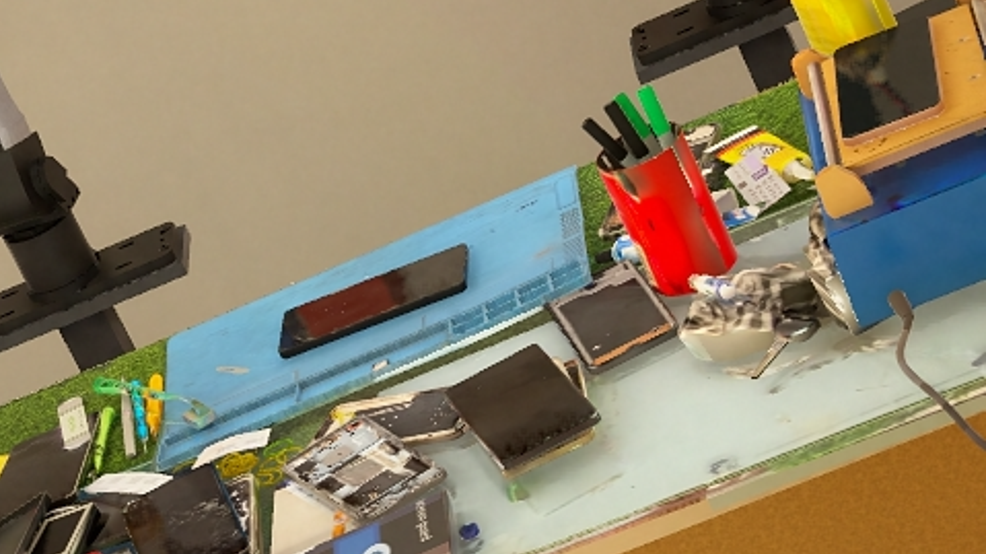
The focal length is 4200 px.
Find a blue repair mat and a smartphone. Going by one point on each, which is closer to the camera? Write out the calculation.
Blue repair mat: pixel (505, 237), depth ~ 329.9 cm
Smartphone: pixel (896, 75), depth ~ 293.0 cm
Depths: 293.0 < 329.9
Answer: smartphone
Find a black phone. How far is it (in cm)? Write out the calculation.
Location: (326, 309)
Opposite edges: (280, 337), (469, 265)
Apparent span = sqrt((469 - 280)**2 + (337 - 265)**2) = 202 px
Real span ~ 16.1 cm
Distance = focal length * real span / apparent span = 4200 * 16.1 / 202 = 334.8 cm
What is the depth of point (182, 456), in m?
3.171
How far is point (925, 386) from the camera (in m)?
2.710
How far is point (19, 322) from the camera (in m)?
3.534
